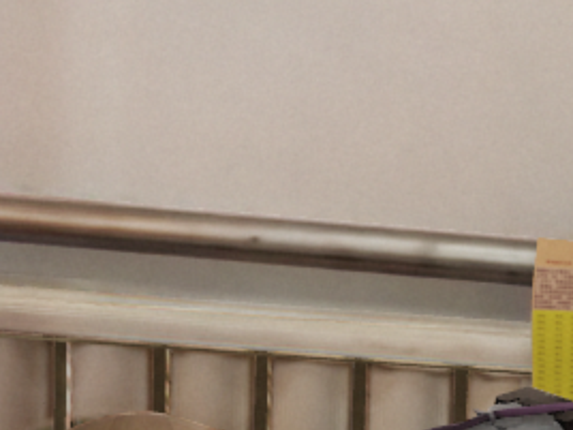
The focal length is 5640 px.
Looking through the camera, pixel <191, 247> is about 4.53 metres away.
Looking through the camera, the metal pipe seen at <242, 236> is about 4.53 metres away.
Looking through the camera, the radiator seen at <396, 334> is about 4.55 metres away.
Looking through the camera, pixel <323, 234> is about 4.52 metres away.
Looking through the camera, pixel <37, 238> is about 4.55 metres away.
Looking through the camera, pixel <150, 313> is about 4.57 metres away.
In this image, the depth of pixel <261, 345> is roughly 4.56 metres.
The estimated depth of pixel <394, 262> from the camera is 4.52 metres.
